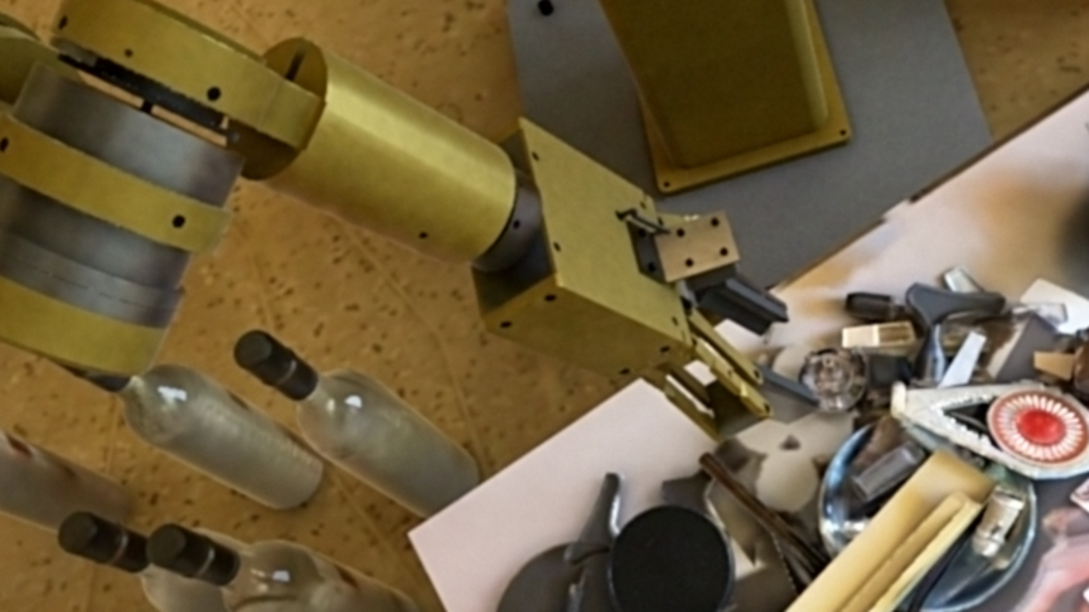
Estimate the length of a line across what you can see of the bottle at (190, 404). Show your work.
Actual size: about 7.4 cm
Edge pixels: (166, 453), (206, 375)
Size in the image = sqrt((206 - 166)^2 + (453 - 375)^2) = 88 px
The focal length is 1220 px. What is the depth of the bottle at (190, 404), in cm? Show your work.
Distance from the camera = focal length * actual size / size in the image = 1220 * 7.4 / 88 = 102.6 cm
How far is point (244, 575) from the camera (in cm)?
89.9
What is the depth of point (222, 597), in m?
0.965
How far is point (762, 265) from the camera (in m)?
1.158
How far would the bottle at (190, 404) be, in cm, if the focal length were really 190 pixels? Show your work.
Distance from the camera = focal length * actual size / size in the image = 190 * 7.4 / 88 = 16.0 cm
